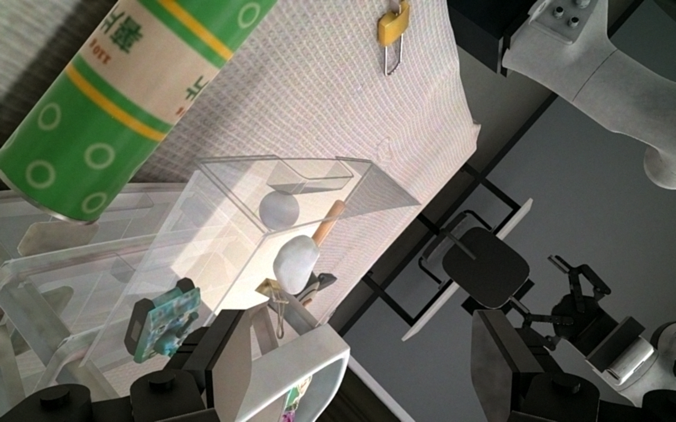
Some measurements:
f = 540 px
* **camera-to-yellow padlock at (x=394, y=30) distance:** 56.9cm
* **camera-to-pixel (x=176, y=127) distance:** 43.6cm
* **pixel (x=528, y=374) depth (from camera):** 11.1cm
